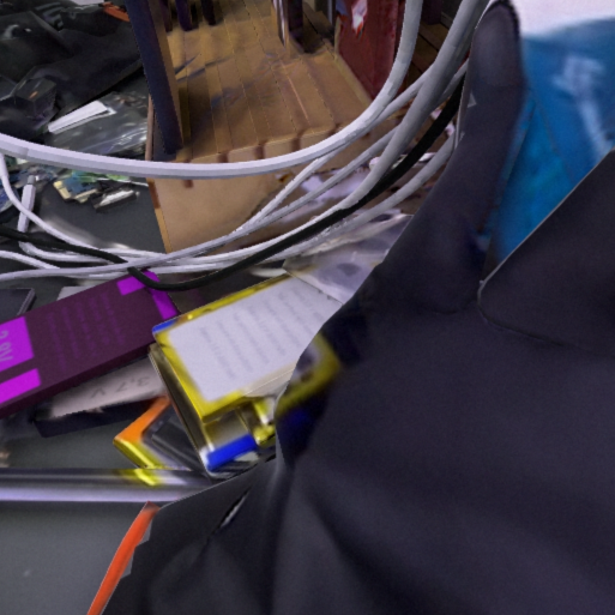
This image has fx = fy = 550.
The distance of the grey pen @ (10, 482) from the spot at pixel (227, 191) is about 5.5 inches.
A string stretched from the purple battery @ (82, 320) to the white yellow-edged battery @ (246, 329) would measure 2.8 inches.
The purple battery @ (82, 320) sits 9.0 inches from the camera.
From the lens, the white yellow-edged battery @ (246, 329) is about 8.2 inches away.
